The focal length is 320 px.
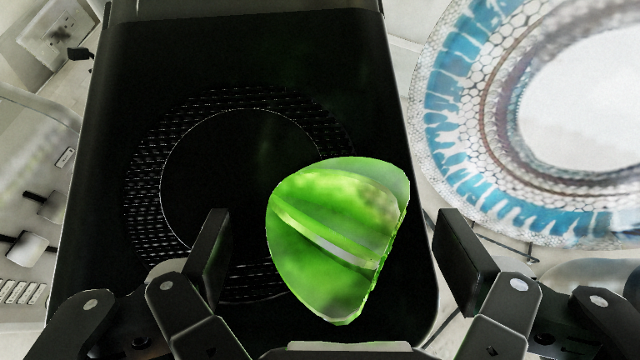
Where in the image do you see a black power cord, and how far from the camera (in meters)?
(428, 342), 0.408 meters

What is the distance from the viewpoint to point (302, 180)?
0.386ft

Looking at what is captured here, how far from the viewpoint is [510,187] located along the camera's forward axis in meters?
0.46

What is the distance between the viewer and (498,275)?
96mm

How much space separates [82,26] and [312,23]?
0.63 meters

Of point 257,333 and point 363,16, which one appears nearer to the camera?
point 257,333

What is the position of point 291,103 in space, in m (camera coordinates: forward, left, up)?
(0.176, 0.016, 0.041)

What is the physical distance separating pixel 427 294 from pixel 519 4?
337mm

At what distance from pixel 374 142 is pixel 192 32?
12.3cm

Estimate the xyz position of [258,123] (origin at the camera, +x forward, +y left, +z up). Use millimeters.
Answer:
(168, 32, 29)

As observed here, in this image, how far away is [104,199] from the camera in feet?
0.50

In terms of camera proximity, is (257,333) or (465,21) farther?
(465,21)

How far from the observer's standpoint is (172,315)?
83 millimetres

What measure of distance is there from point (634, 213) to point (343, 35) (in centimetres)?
47.4

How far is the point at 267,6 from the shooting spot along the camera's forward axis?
202mm

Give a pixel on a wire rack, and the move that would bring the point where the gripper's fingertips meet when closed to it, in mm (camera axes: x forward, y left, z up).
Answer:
(530,257), offset (302, -286, -93)

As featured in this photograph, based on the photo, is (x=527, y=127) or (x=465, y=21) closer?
(x=465, y=21)

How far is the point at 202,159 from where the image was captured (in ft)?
0.52

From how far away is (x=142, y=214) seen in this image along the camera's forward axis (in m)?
0.15
